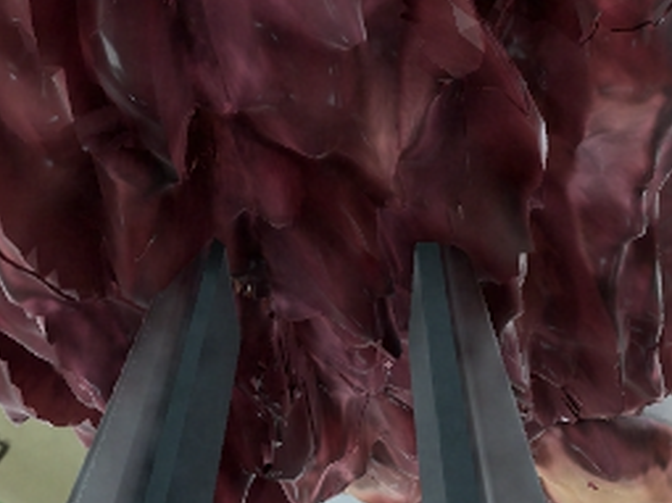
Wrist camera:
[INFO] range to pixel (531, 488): 6.1 cm.
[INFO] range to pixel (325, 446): 13.6 cm.
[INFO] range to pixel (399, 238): 9.6 cm.
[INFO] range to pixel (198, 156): 9.9 cm.
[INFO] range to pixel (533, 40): 9.9 cm.
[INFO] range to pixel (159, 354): 7.4 cm.
